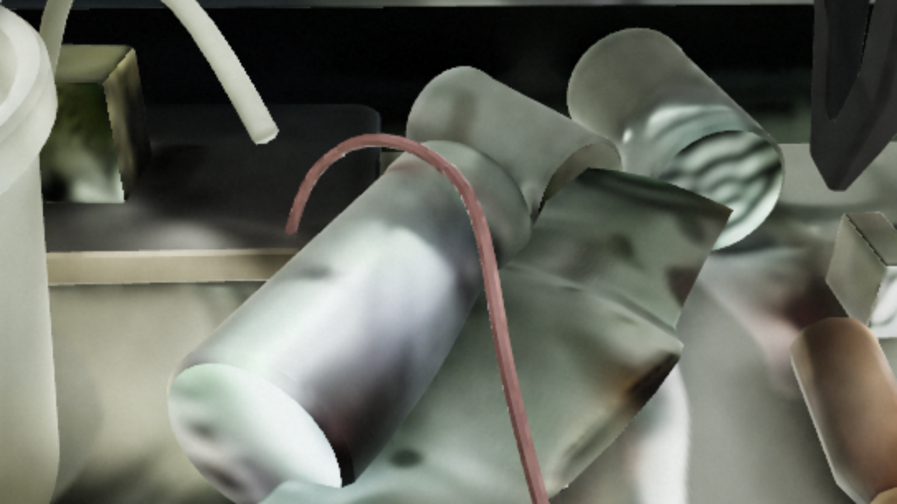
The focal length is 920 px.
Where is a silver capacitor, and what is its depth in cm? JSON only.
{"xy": [303, 339], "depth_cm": 14.7}
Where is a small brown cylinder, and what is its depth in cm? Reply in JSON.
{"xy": [863, 450], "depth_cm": 16.1}
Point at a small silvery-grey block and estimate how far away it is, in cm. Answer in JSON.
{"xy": [874, 255], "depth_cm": 20.4}
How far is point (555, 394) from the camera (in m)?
0.170
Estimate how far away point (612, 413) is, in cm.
16.9
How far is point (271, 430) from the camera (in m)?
0.146
